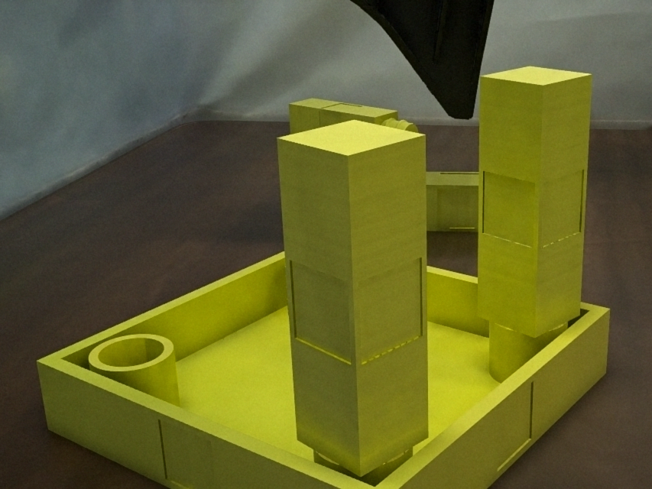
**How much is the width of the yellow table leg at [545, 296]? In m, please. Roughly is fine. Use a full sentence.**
For the yellow table leg at [545, 296], the width is 0.04m.

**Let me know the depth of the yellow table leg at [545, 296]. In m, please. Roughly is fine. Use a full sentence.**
Along the camera's viewing axis, the yellow table leg at [545, 296] is 0.36m out.

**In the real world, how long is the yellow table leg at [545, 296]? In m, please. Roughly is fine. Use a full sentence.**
The true length of the yellow table leg at [545, 296], not its pixel size, is 0.10m.

